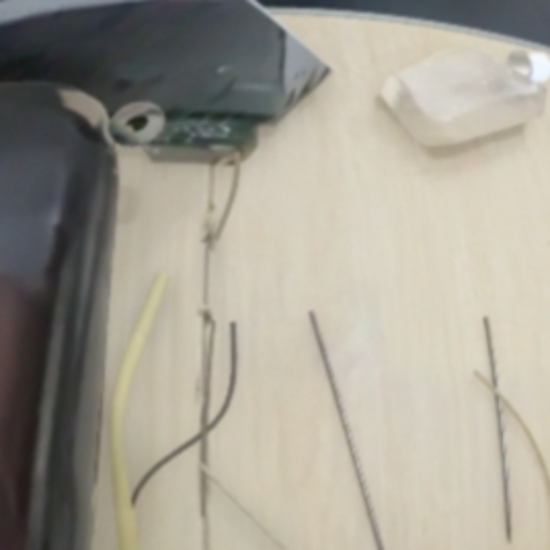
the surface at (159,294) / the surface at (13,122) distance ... 4 inches
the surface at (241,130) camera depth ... 10 inches
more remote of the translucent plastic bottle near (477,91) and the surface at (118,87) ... the translucent plastic bottle near (477,91)
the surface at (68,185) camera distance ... 6 inches
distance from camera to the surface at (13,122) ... 6 inches
